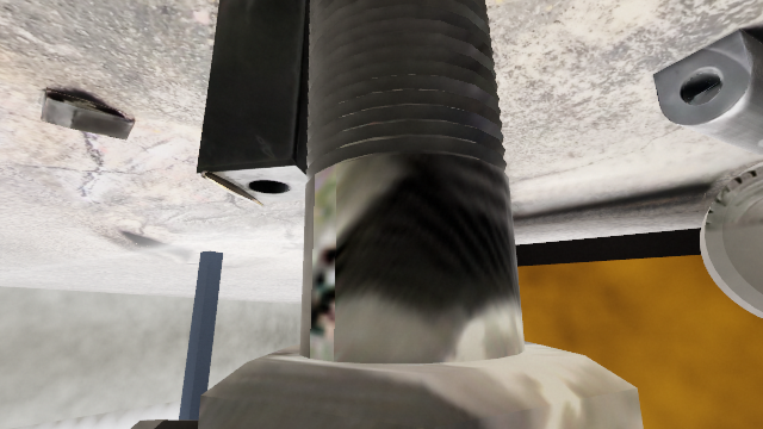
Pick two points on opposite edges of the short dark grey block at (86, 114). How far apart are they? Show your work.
Actual size ≈ 7.0 cm
Opposite edges: (82, 131), (91, 101)
Size in the image = √((91 - 82)² + (131 - 101)²) = 31 px
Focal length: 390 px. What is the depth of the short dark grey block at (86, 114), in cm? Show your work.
Depth = focal length × actual size / size in the image = 390 × 7.0 / 31 = 88.1 cm
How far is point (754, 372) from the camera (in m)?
1.314
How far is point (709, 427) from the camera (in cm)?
134.2
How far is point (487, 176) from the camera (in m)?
0.074
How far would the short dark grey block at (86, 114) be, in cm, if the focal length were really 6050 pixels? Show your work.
Depth = focal length × actual size / size in the image = 6050 × 7.0 / 31 = 1366.1 cm
